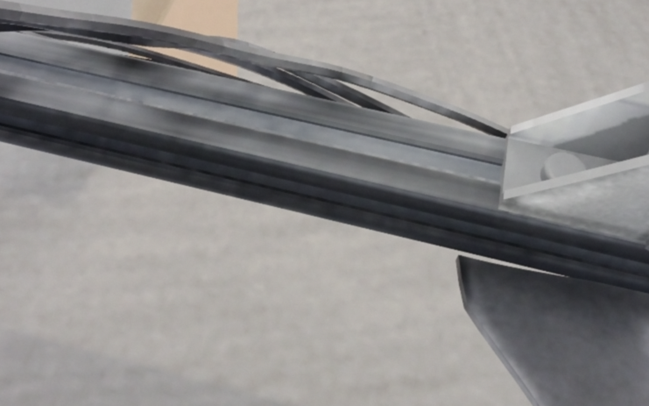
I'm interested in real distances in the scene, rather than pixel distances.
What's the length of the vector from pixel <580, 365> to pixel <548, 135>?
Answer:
49 mm
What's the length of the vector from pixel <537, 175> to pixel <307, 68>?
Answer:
55 mm
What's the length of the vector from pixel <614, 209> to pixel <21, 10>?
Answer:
110 mm
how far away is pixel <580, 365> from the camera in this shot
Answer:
128 mm
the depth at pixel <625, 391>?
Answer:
125 mm
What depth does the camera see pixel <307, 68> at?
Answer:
137 mm
